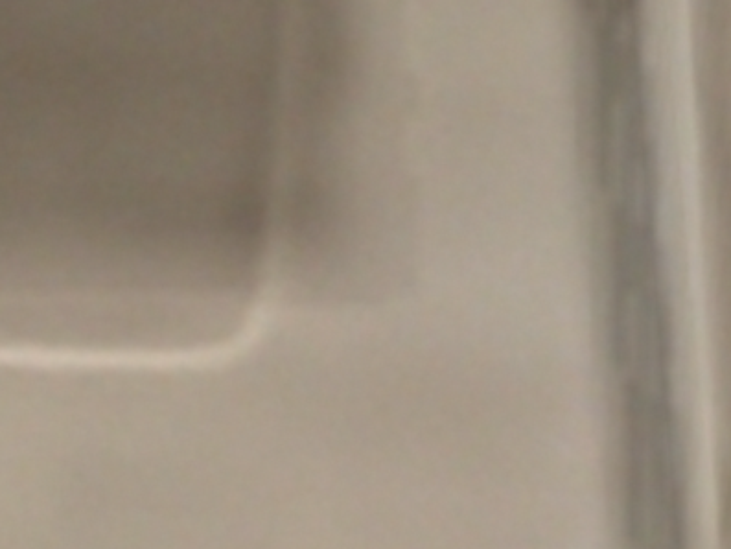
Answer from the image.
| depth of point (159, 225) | 22.9 cm |
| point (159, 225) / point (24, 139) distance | 1.9 cm |
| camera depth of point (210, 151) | 23.1 cm |
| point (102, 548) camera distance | 22.3 cm |
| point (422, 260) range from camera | 22.7 cm |
